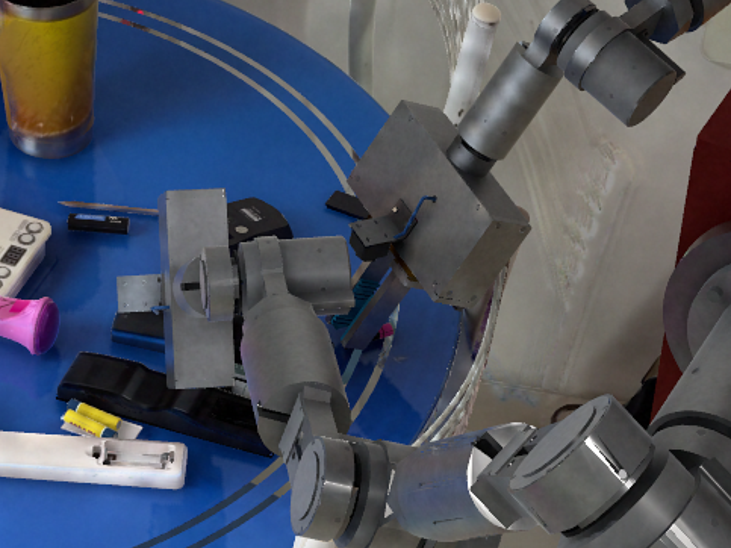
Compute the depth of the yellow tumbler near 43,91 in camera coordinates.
2.45 metres
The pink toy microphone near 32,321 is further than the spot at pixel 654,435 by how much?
0.68 metres
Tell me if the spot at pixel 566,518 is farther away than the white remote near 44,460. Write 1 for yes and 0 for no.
0
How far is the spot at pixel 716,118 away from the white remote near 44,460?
0.70 metres
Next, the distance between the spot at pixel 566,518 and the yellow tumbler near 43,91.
1.03 metres
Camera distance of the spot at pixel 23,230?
2.39 metres
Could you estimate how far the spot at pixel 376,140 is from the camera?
2.31 metres
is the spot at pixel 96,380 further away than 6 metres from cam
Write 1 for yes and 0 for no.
0
